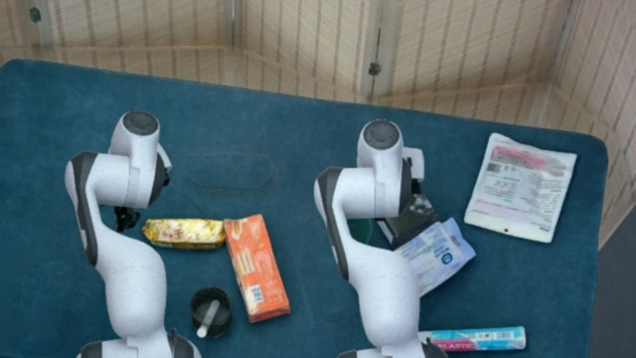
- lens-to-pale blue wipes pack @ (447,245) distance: 4.50 metres.
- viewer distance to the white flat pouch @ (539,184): 4.61 metres.
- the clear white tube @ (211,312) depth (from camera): 4.41 metres.
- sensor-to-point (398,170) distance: 3.92 metres.
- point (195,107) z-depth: 4.69 metres.
